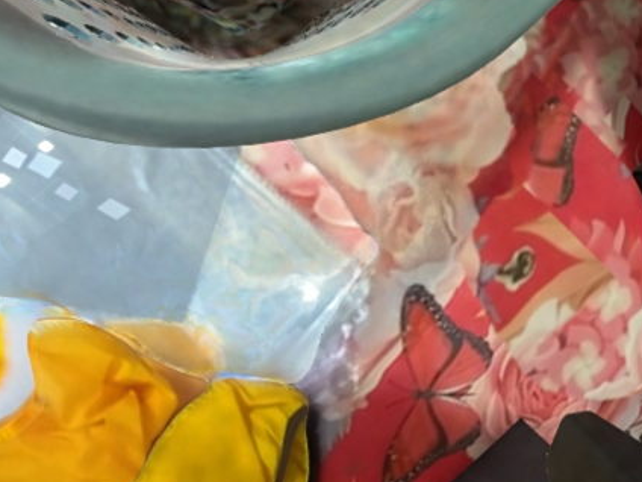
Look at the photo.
**Pick the nearer of pixel (143, 112) and pixel (167, 476).**
pixel (143, 112)

**Pixel (8, 314) farther than pixel (429, 5) by?**
about 28.8cm

**Guess how far the orange cloth at (106, 387) is from the lens.**
about 36.1cm

